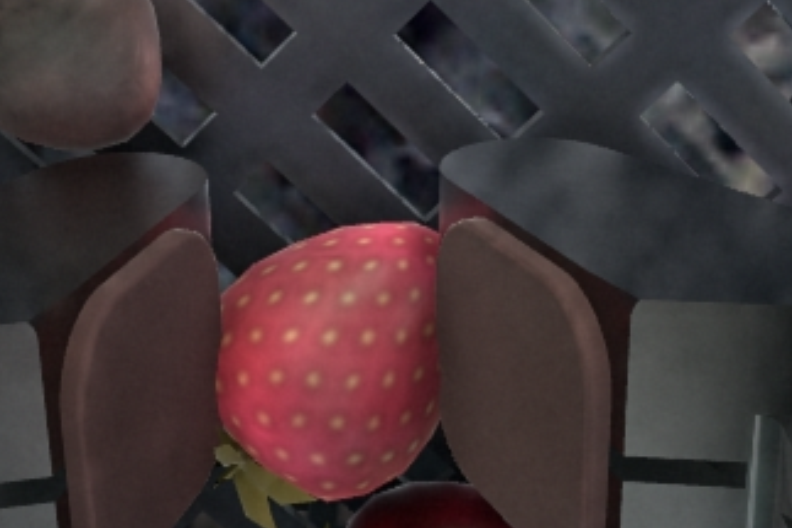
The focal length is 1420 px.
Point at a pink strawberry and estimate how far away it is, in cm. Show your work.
Pixel: (302, 320)
Opposite edges: (326, 233), (326, 500)
Span in pixels = 500 - 233 = 267 px
Real span: about 2.9 cm
Depth = focal length * real span / span in pixels = 1420 * 2.9 / 267 = 15.4 cm
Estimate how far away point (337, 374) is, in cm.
14.9
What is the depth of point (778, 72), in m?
0.440
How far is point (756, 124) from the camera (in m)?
0.179
